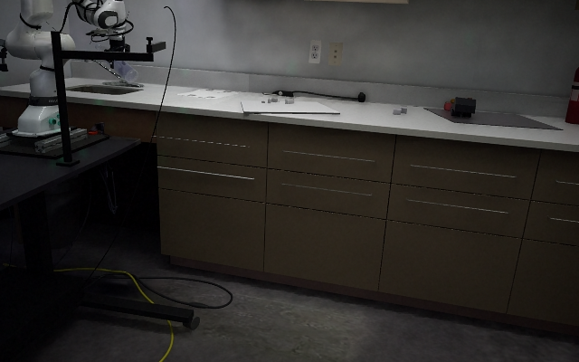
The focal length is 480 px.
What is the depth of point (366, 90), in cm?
253.5
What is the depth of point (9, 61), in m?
2.786
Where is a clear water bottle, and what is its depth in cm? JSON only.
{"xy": [128, 75], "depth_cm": 242.7}
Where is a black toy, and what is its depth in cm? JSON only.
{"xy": [469, 105], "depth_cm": 216.0}
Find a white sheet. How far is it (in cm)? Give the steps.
Pixel: (219, 93)
Opposite edges: (180, 93), (238, 93)
Size in pixels = 238 - 180 = 58 px
Physical size ≈ 31.0 cm
Depth = focal length · physical size / size in pixels = 480 · 31.0 / 58 = 256.6 cm
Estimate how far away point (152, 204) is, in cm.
287.2
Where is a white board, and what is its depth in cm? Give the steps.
Pixel: (267, 107)
Opposite edges: (242, 106), (330, 108)
Size in pixels = √((330 - 242)² + (108 - 106)²) = 88 px
Physical size ≈ 41.1 cm
Depth = focal length · physical size / size in pixels = 480 · 41.1 / 88 = 224.2 cm
